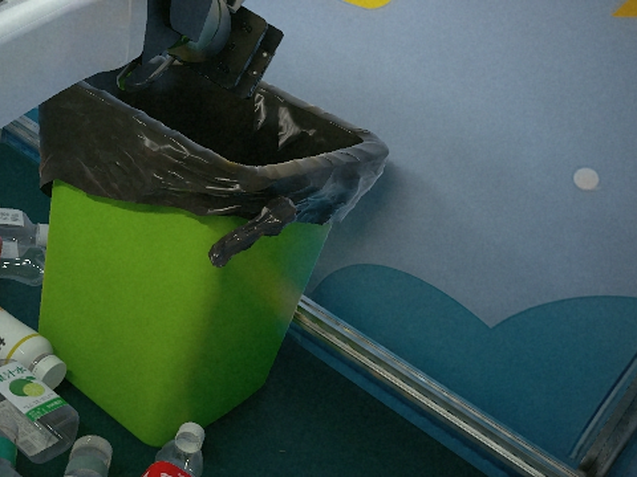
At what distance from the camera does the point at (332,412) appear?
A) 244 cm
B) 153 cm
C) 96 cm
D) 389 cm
C) 96 cm
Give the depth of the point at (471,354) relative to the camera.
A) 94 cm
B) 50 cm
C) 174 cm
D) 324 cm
A) 94 cm
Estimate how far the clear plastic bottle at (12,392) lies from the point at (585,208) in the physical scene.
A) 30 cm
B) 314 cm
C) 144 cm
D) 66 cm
D) 66 cm
